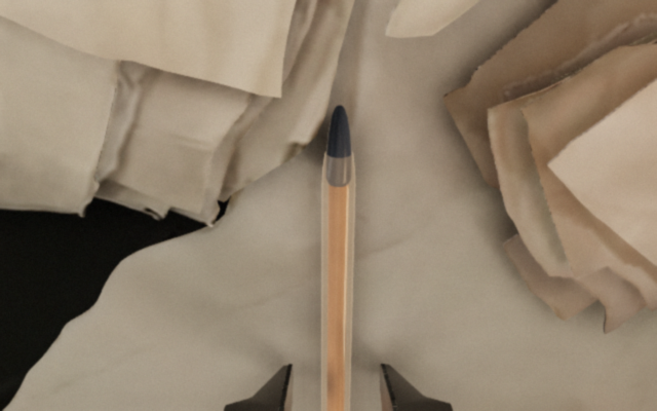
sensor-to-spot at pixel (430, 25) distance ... 5.2 inches.
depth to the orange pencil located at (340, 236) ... 6.3 inches.
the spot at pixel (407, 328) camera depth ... 7.1 inches.
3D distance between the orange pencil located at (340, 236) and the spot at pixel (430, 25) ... 2.1 inches.
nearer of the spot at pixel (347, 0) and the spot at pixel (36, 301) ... The spot at pixel (347, 0).
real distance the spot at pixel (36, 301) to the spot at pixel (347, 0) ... 4.5 inches.
